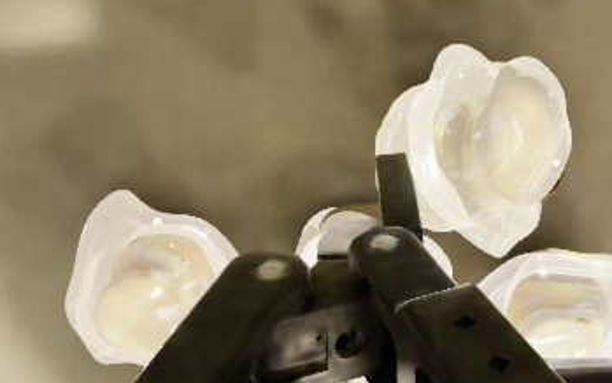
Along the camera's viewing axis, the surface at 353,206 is 8 inches out.
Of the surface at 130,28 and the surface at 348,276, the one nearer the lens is the surface at 348,276.
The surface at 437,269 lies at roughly 5 inches from the camera.
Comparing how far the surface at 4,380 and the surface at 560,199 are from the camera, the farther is the surface at 4,380.
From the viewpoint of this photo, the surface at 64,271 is 9 inches away.
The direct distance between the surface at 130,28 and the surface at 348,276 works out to 4 inches.
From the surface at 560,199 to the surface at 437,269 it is 4 inches.
